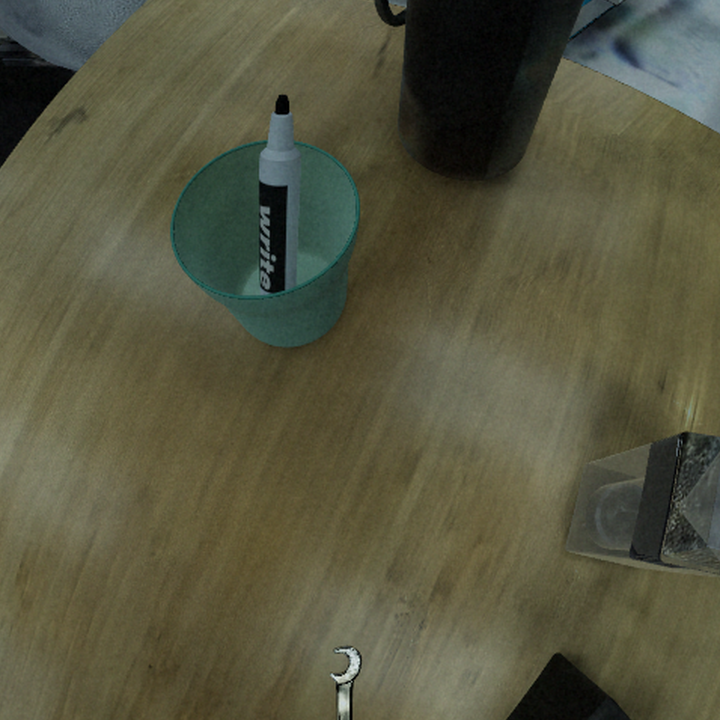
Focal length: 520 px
**Let me know whether pixel column 509, row 104 is farther from the camera than 0.6 m.**
No.

**Roughly how far is pixel column 368, row 103 from pixel column 509, row 104 in the actual scene?**
Straight line: 0.119 m.

**how far is pixel column 0, row 202 from pixel column 666, row 235 in real life**
I'd say 0.458 m.

**How far is pixel column 666, row 235 from where the picture was taken?**
Around 0.286 m.

**Now find how far pixel column 303, row 511 is from pixel column 214, row 407.**
Estimated: 0.070 m.

**Camera distance of pixel column 368, row 103?**
Pixel column 368, row 103 sits about 0.319 m away.

**Distance of pixel column 604, row 155 from camera < 0.22 m?**
No.

**Give me the depth of pixel column 303, row 511.**
Depth: 0.242 m.

